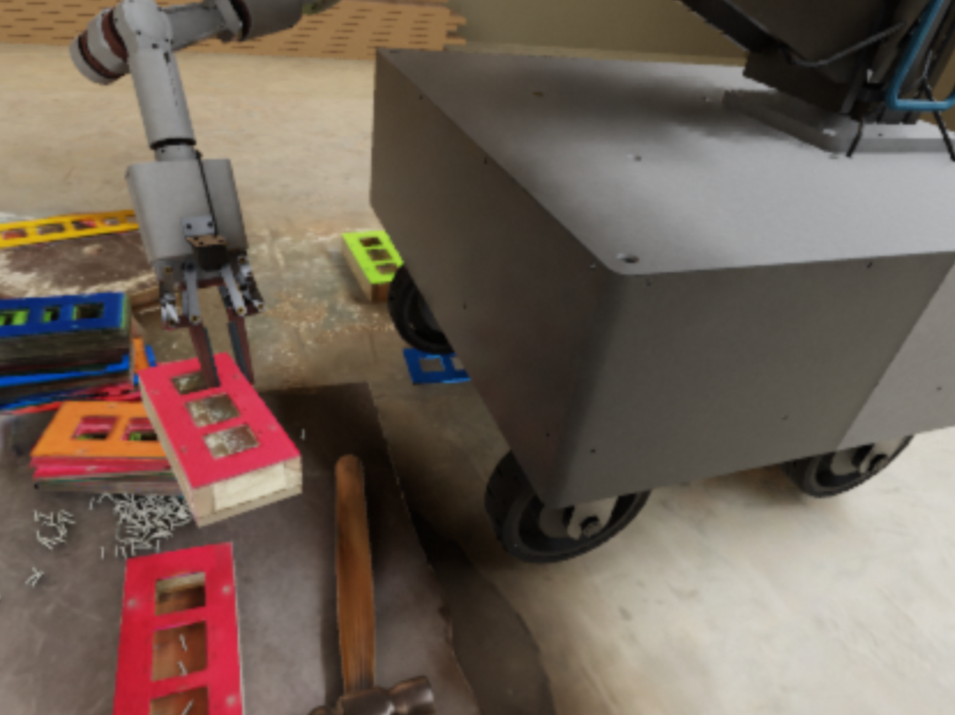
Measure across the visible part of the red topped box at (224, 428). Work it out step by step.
True span: about 8.7 cm
Endpoints: (166, 455), (267, 409)
Apparent span = sqrt((267 - 166)^2 + (455 - 409)^2) = 111 px
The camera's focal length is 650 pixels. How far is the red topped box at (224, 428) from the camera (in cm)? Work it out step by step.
Distance = focal length * true span / apparent span = 650 * 8.7 / 111 = 50.9 cm
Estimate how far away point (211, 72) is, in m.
2.06
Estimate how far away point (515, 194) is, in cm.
46.1
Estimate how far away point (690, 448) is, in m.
0.48
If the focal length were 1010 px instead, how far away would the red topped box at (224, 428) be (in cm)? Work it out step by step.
Distance = focal length * true span / apparent span = 1010 * 8.7 / 111 = 79.2 cm
